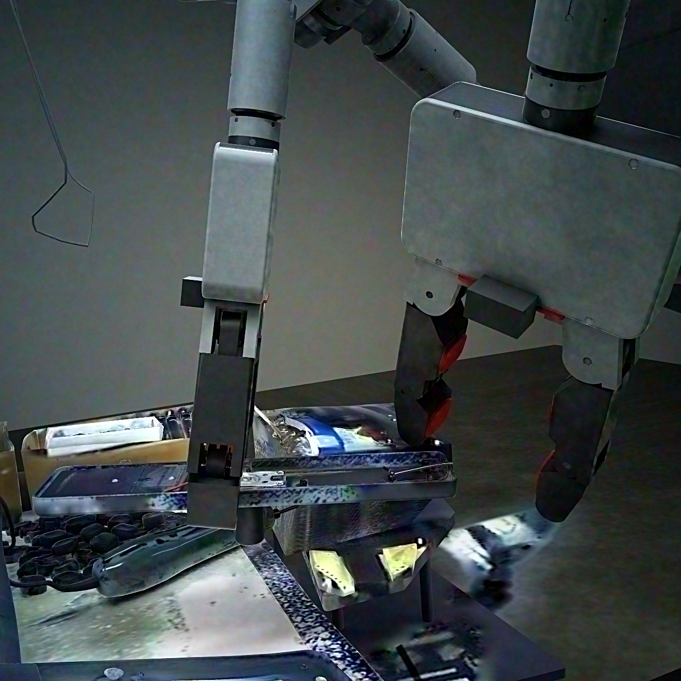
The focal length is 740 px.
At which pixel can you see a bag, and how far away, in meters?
(368, 423), 1.325 meters

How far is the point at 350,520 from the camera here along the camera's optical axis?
138.2cm

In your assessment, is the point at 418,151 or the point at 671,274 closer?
the point at 671,274

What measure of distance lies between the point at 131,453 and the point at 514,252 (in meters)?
0.704

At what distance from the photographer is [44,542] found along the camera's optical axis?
866mm

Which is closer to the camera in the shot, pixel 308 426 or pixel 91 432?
pixel 91 432

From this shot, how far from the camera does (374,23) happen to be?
2.854 ft

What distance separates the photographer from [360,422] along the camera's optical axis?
132.8cm

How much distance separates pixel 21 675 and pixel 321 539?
0.961 metres

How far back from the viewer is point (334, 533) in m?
1.406

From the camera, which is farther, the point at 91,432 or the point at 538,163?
the point at 91,432

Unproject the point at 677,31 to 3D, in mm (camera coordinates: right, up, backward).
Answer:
(275, 252, -602)

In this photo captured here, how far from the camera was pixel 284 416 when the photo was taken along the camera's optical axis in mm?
1571

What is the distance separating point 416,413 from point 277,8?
34.0 cm

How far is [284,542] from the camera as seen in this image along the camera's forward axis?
1.404 metres

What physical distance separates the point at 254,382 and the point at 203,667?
0.801 feet

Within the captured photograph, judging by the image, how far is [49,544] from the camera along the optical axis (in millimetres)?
865

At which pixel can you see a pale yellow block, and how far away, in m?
(401, 558), 1.317 m

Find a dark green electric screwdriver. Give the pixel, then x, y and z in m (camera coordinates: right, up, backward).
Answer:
(115, 580), at (-0.224, -0.239, -0.733)

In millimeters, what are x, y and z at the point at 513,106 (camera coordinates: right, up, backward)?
(105, 142, -449)
